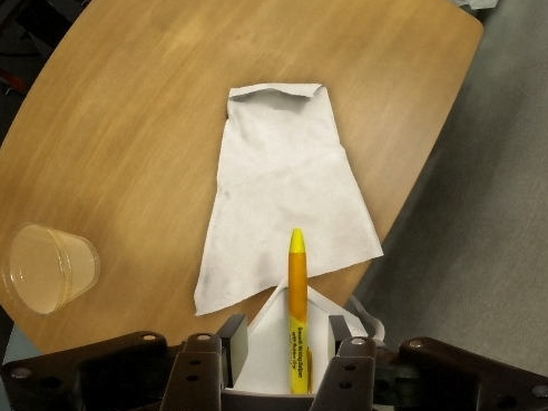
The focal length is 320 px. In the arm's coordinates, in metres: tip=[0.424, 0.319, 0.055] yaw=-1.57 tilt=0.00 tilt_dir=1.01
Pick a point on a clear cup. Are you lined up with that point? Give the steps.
Clear cup: pixel (28, 273)
Where the gripper would land: (291, 304)
Error right in the picture ≈ -0.274 m
Error up in the picture ≈ -0.012 m, after correcting for the viewing angle (in raw pixels, the point is above the landing spot)
Picture right, in the arm's axes = (cos(yaw), sin(yaw)) = (cos(-1.57), sin(-1.57)) = (0.001, -1.000)
Picture up, in the arm's axes = (-sin(yaw), cos(yaw)) = (1.000, 0.001)
Move = error right × picture right + error up × picture up = -0.274 × (0.001, -1.000) + (-0.012) × (1.000, 0.001) = (-0.012, 0.274) m
Target = tip + move = (0.424, 0.319) + (-0.012, 0.274) = (0.412, 0.593) m
Distance to move = √((-0.012)² + 0.274²) = 0.274 m
Lined up (within 0.02 m)? 0.274 ≥ 0.02, so no
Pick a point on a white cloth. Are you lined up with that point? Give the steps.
White cloth: pixel (291, 124)
Where the gripper would land: (291, 304)
Error right in the picture ≈ -0.005 m
Error up in the picture ≈ 0.145 m
Picture right, in the arm's axes = (cos(yaw), sin(yaw)) = (cos(-1.57), sin(-1.57)) = (0.001, -1.000)
Picture up, in the arm's axes = (-sin(yaw), cos(yaw)) = (1.000, 0.001)
Move = error right × picture right + error up × picture up = -0.005 × (0.001, -1.000) + 0.145 × (1.000, 0.001) = (0.145, 0.005) m
Target = tip + move = (0.424, 0.319) + (0.145, 0.005) = (0.569, 0.324) m
Distance to move = √(0.145² + 0.005²) = 0.145 m
Lined up (within 0.02 m)? 0.145 ≥ 0.02, so no
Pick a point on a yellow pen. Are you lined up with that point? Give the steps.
Yellow pen: pixel (297, 387)
Where the gripper would land: (291, 304)
Error right in the picture ≈ 0.004 m
Error up in the picture ≈ -0.060 m
Picture right, in the arm's axes = (cos(yaw), sin(yaw)) = (cos(-1.57), sin(-1.57)) = (0.001, -1.000)
Picture up, in the arm's axes = (-sin(yaw), cos(yaw)) = (1.000, 0.001)
Move = error right × picture right + error up × picture up = 0.004 × (0.001, -1.000) + (-0.060) × (1.000, 0.001) = (-0.060, -0.004) m
Target = tip + move = (0.424, 0.319) + (-0.060, -0.004) = (0.364, 0.315) m
Distance to move = √((-0.060)² + (-0.004)²) = 0.060 m
Lined up (within 0.02 m)? 0.060 ≥ 0.02, so no
